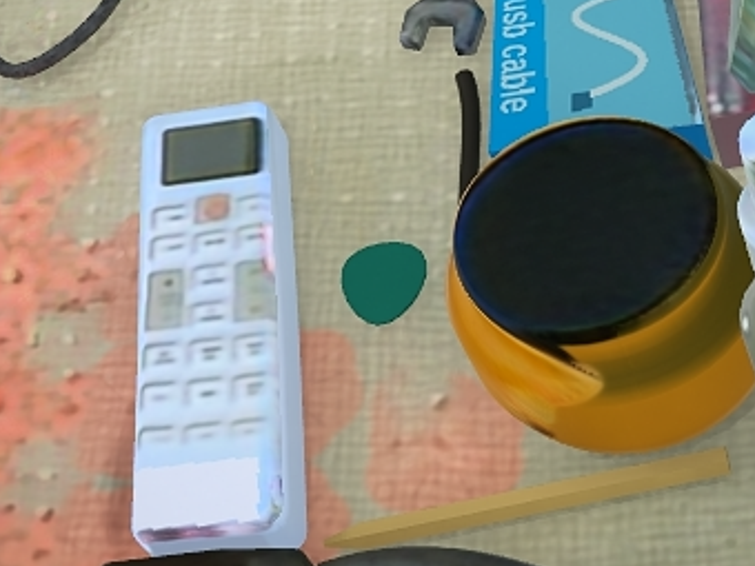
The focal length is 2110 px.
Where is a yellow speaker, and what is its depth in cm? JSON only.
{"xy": [631, 271], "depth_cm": 51.1}
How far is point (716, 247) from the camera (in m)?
0.510
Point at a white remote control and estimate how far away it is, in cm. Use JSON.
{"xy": [232, 174], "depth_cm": 62.1}
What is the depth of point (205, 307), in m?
0.593
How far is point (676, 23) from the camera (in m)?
0.605
